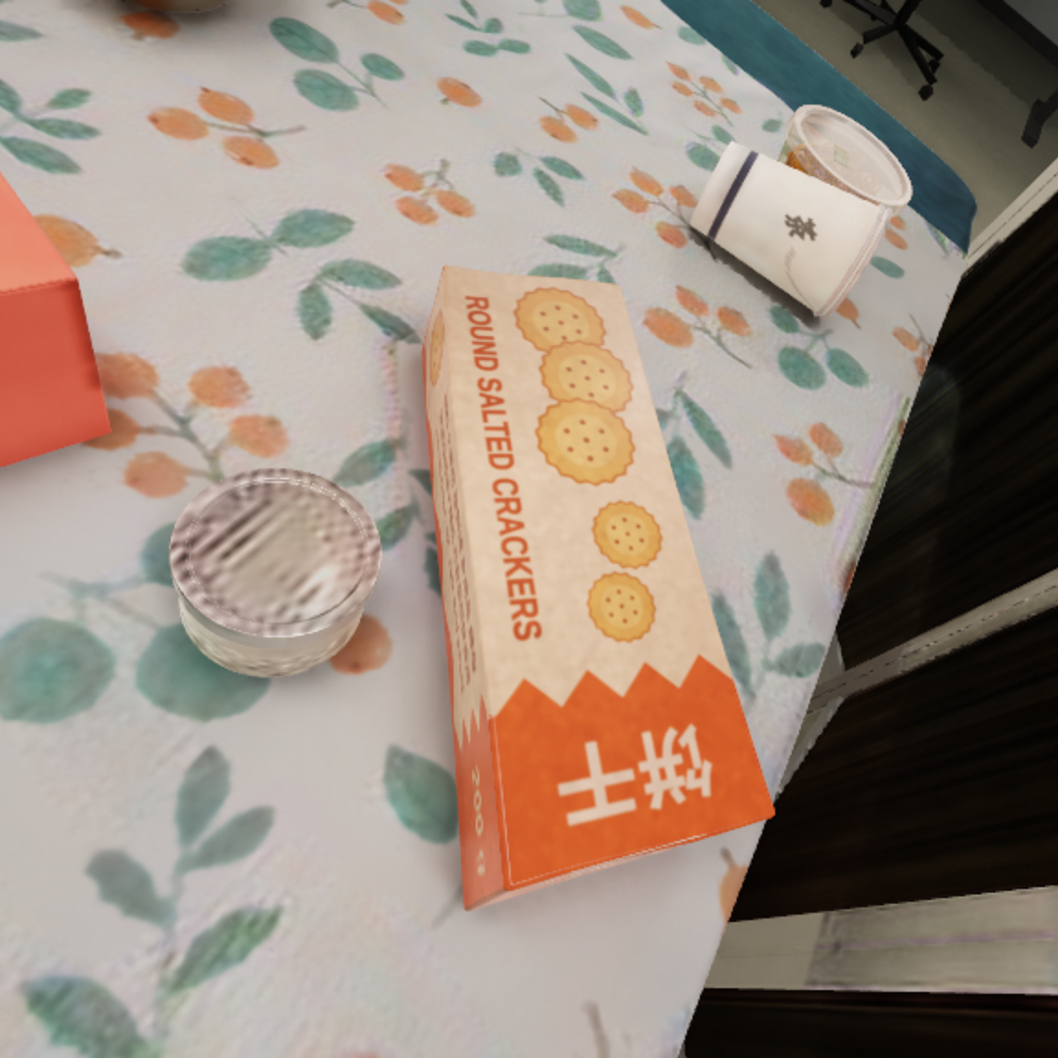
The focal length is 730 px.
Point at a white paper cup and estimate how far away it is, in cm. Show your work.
Location: (809, 250)
Endpoints: (705, 188), (865, 268)
Size in the image = √((865 - 705)² + (268 - 188)²) = 179 px
True size ≈ 10.3 cm
Depth = focal length · true size / size in the image = 730 · 10.3 / 179 = 42.0 cm
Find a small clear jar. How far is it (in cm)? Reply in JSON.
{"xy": [281, 667], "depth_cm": 21.9}
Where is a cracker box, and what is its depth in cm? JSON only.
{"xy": [544, 625], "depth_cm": 21.7}
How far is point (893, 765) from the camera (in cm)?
82.0
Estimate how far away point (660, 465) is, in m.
0.268
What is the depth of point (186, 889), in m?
0.193
